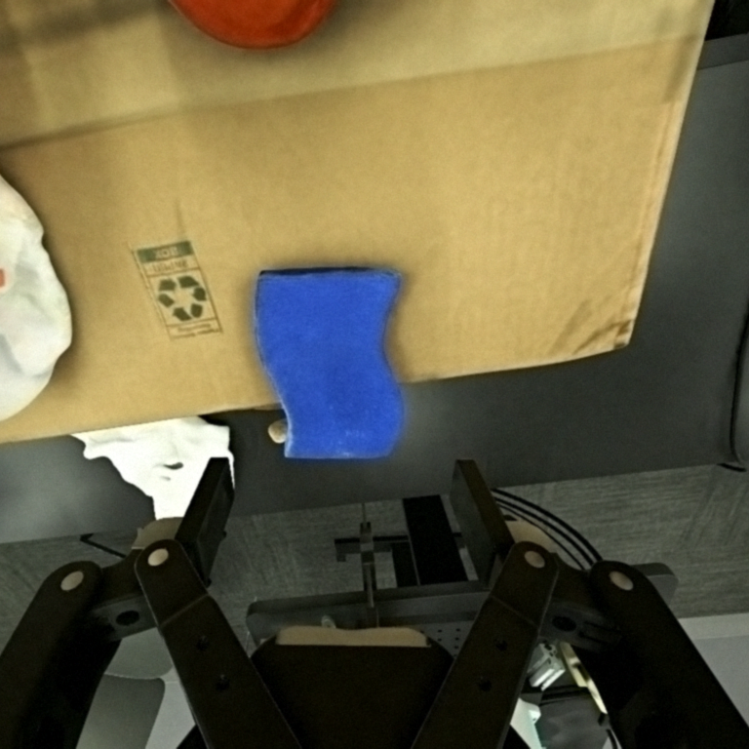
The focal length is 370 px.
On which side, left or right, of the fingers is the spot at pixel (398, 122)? That's right.
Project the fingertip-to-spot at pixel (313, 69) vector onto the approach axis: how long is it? Around 6.0 cm forward.
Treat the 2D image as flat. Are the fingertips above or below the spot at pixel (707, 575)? The fingertips appear above the spot at pixel (707, 575) in the 2D image.
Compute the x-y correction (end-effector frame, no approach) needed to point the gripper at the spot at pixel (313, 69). 1.1 cm left and 14.1 cm up to line up with the spot at pixel (313, 69).
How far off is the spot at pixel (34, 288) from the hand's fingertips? I estimate 16.6 cm.
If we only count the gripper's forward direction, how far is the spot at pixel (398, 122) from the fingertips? The spot at pixel (398, 122): 6.1 cm.
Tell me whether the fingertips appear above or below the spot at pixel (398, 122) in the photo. In the photo, the fingertips are below the spot at pixel (398, 122).
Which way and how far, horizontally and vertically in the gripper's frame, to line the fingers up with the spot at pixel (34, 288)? In gripper coordinates, pointing the fingers straight at the spot at pixel (34, 288) calls for a shift of 14.6 cm left and 5.7 cm up.
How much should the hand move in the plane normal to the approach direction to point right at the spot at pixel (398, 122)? The in-plane displacement from the gripper axis to the spot at pixel (398, 122) amounts to 2.4 cm right and 12.4 cm up.
